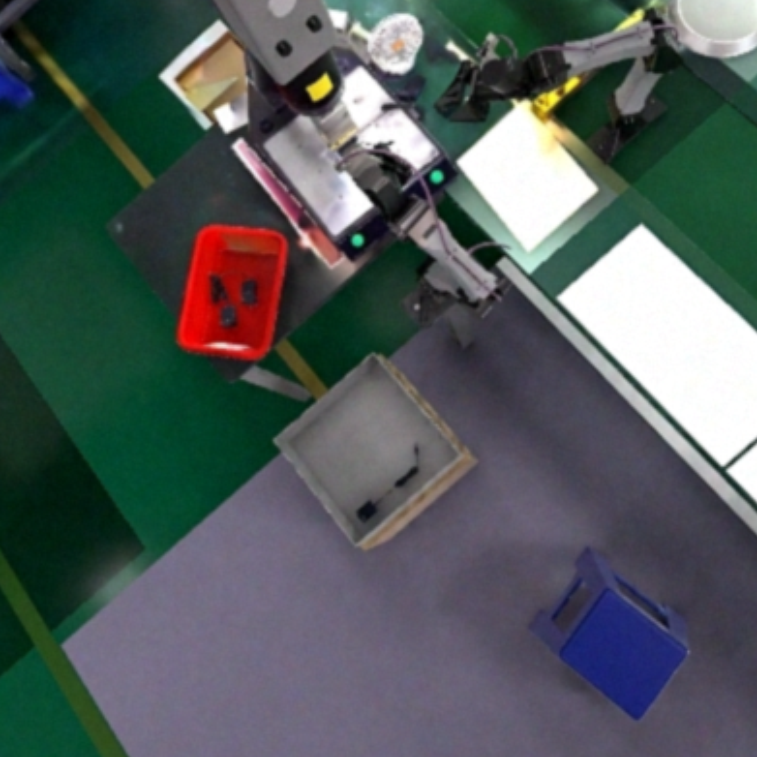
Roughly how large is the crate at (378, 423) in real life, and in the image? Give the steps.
Real size ≈ 38.9 cm
Edge pixels: (321, 398), (411, 503)
Apparent size = √((411 − 321)² + (503 − 398)²) = 138 px
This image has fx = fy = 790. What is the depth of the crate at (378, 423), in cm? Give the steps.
Depth = focal length × real size / apparent size = 790 × 38.9 / 138 = 222.7 cm
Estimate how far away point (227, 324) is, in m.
2.10
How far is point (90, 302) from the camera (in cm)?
310.1
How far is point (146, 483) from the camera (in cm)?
289.4
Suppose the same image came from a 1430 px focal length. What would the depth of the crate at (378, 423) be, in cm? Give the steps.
Depth = focal length × real size / apparent size = 1430 × 38.9 / 138 = 403.1 cm
